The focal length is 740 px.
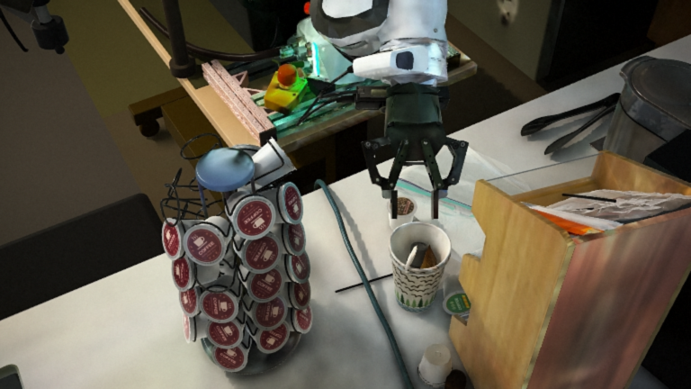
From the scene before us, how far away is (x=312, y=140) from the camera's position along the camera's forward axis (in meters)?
1.573

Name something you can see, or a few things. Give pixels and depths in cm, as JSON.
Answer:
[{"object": "patterned paper cup", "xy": [411, 300], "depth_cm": 107.5}]

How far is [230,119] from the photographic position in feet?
5.224

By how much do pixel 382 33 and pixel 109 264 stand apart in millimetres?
1585

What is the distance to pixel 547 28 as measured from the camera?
264.0 cm

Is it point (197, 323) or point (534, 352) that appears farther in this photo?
point (197, 323)

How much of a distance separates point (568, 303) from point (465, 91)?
2.195 meters

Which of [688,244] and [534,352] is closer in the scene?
[688,244]

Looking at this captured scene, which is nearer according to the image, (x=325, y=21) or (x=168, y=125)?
(x=325, y=21)

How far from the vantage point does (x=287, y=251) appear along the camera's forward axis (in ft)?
2.927

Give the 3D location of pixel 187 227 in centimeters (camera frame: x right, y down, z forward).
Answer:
(-18.4, 3.8, 86.2)

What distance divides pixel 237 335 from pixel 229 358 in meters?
0.061

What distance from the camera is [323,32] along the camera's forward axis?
963 millimetres

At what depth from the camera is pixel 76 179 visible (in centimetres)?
254.6

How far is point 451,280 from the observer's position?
1099mm

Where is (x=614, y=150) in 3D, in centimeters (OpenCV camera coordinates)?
(36.8, -6.0, 101.0)

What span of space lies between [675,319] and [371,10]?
0.550 metres

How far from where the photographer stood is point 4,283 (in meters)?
2.219
